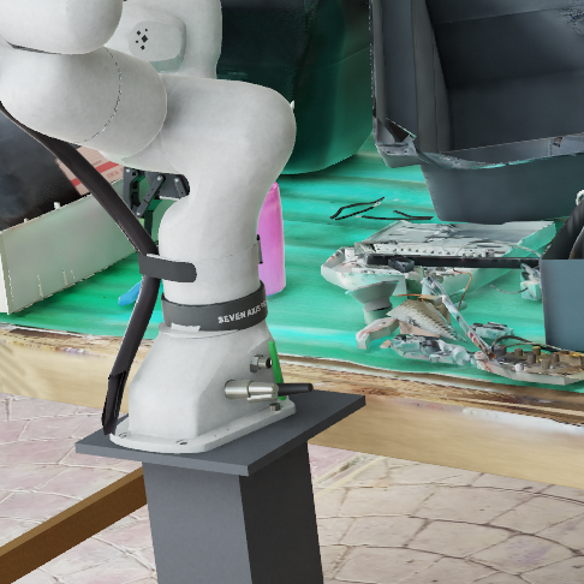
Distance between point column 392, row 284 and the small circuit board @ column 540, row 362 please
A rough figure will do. About 0.3 metres
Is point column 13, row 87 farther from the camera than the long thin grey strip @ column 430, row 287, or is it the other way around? The long thin grey strip @ column 430, row 287
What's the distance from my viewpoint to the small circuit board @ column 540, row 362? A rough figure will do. About 4.0 metres
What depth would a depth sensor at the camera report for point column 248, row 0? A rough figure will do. About 4.7 metres
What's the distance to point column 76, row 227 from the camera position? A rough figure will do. About 4.5 metres
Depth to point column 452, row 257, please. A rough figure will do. About 4.3 metres
